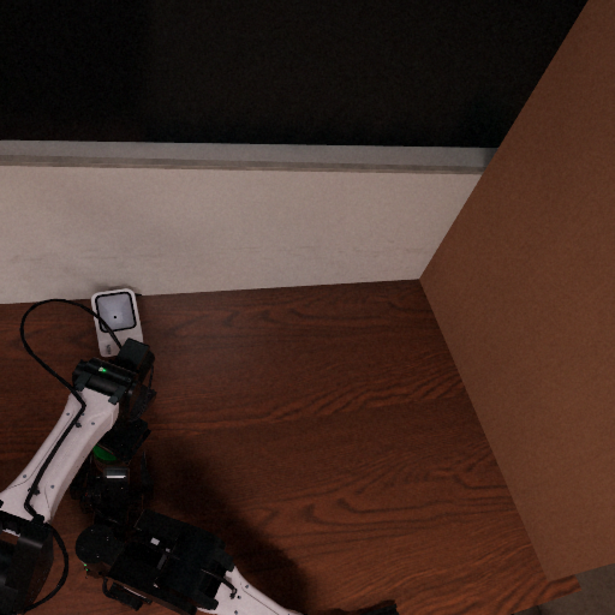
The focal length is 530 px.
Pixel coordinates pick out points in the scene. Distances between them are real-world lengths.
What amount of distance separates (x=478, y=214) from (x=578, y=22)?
0.417 m

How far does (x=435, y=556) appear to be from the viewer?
1070 mm

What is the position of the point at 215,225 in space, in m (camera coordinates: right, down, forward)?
(-0.191, -0.171, 1.105)

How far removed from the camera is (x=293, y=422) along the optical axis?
1155 mm

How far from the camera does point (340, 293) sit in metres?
1.390

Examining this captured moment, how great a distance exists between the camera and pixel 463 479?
46.48 inches

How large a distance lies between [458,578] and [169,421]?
65.9cm

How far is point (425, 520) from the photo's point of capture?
1107mm

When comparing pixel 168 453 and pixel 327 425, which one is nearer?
pixel 168 453

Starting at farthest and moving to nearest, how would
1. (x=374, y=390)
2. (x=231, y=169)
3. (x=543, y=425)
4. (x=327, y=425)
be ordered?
(x=374, y=390)
(x=327, y=425)
(x=543, y=425)
(x=231, y=169)

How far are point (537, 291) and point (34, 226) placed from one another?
97.5cm

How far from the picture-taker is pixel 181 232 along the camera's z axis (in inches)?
43.20

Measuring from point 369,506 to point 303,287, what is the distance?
1.819ft

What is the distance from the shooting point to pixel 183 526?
69.0 cm

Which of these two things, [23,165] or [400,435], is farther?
[400,435]

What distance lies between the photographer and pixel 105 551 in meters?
0.804

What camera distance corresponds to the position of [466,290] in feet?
4.207

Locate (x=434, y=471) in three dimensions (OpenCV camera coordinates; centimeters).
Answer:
(28.0, 36.3, 117.4)

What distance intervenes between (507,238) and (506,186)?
0.355ft

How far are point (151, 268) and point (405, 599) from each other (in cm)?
84.6

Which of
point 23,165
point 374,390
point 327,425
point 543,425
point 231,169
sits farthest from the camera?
point 374,390

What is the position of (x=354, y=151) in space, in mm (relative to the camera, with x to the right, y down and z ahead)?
(99, -325, 1108)

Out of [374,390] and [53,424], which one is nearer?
[53,424]
